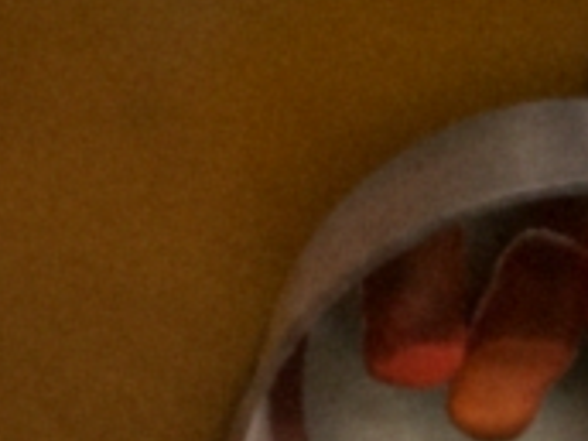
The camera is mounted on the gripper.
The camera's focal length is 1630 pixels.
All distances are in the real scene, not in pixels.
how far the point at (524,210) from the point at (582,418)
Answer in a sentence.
The point at (524,210) and the point at (582,418) are 1.0 in apart.
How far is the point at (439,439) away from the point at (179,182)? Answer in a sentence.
The direct distance between the point at (439,439) and the point at (179,182) works out to 1.6 in.
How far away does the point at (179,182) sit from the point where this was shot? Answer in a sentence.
The distance between the lens and the point at (179,182) is 6.8 in.
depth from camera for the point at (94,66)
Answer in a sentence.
From where the picture was taken, the point at (94,66) is about 6.7 in away.
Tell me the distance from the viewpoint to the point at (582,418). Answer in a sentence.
From the lens, the point at (582,418) is about 7.0 in away.
